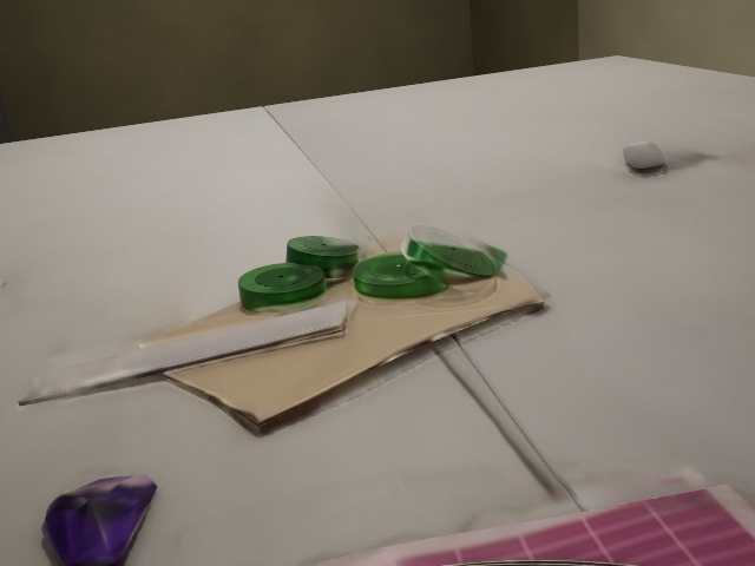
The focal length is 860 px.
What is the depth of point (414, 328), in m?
0.621
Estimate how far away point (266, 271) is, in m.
0.729
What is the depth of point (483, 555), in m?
0.387
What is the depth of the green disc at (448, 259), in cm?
68.3
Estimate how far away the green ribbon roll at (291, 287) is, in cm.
70.2
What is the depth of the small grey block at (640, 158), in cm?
99.2
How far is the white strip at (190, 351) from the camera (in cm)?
60.7
